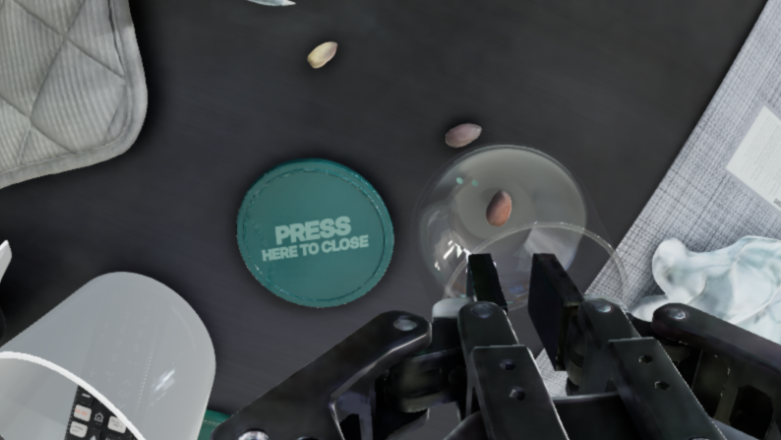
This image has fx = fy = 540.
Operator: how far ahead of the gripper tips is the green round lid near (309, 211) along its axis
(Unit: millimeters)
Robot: 113 mm
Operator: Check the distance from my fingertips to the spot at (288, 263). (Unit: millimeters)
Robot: 158 mm
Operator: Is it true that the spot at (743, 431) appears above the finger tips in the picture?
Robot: No
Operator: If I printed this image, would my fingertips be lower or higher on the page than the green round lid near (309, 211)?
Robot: Lower
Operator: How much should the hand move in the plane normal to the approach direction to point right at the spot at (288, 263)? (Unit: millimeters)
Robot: Left by 101 mm and down by 41 mm
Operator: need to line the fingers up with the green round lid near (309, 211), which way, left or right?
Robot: Left
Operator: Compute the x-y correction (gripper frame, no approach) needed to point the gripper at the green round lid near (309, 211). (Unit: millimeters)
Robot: Left by 86 mm and down by 10 mm
